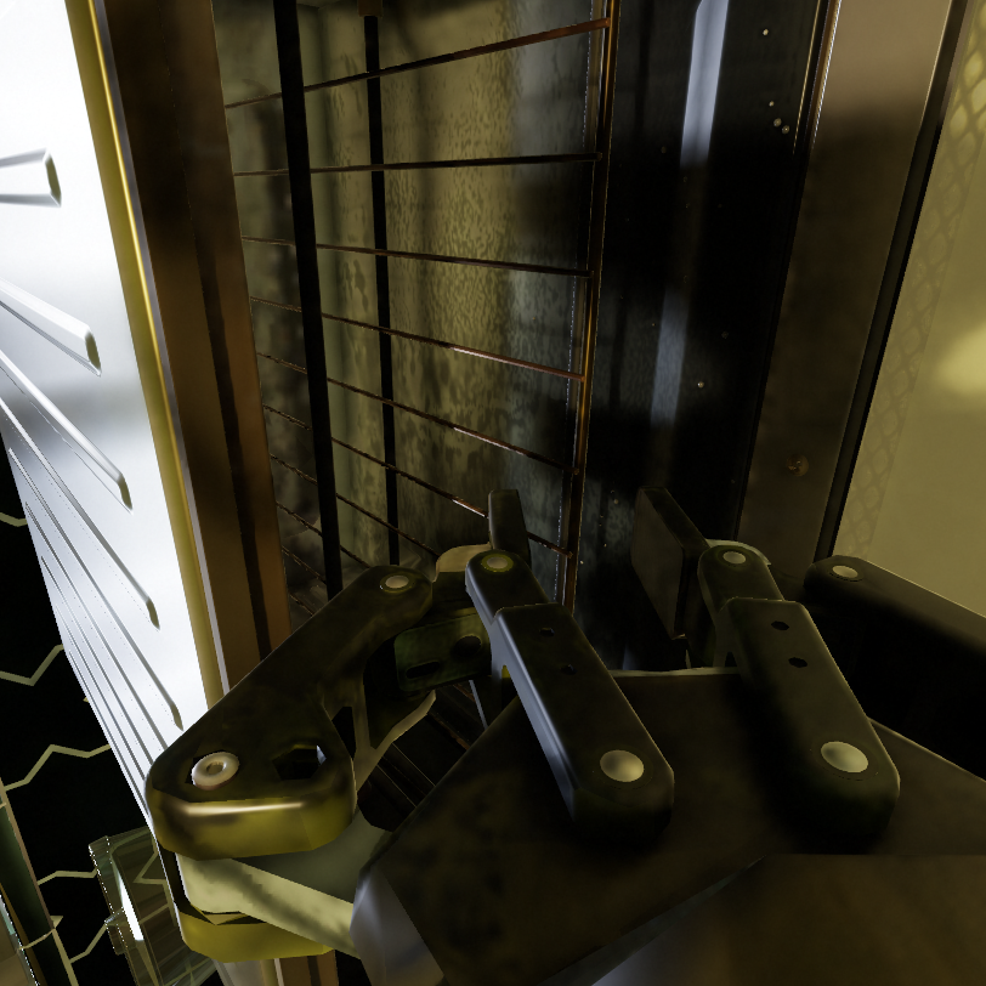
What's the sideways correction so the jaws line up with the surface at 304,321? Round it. left: 8 centimeters
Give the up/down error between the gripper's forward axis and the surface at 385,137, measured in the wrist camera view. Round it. up: 11 centimeters
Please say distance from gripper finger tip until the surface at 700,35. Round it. 16 centimeters
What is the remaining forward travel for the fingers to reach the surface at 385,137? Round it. 24 centimeters
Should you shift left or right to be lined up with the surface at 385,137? left
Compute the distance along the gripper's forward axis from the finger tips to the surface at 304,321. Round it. 7 centimeters
